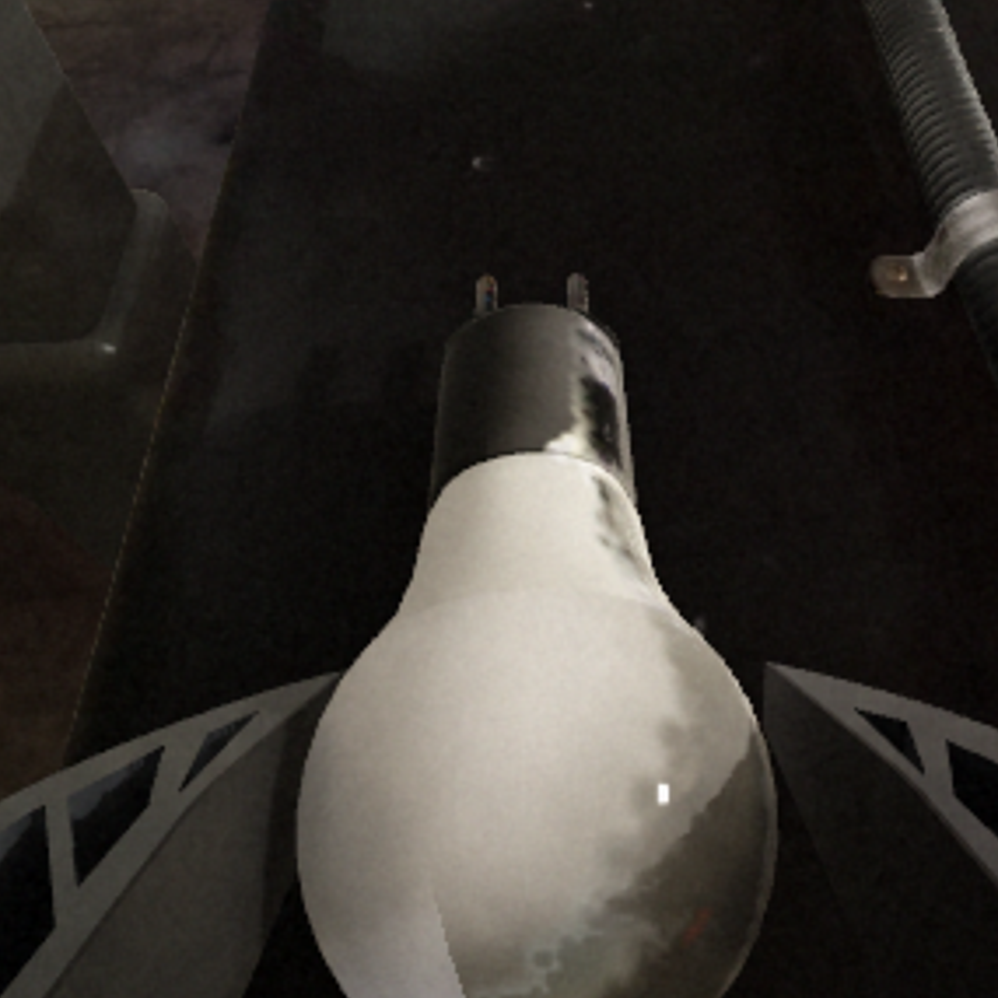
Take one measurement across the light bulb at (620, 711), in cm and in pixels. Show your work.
Real span ≈ 4.8 cm
Edges: (382, 631), (769, 762)
Span in pixels = √((769 − 382)² + (762 − 631)²) = 409 px
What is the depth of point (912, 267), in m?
0.212
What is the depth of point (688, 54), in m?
0.260
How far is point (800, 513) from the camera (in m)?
0.178
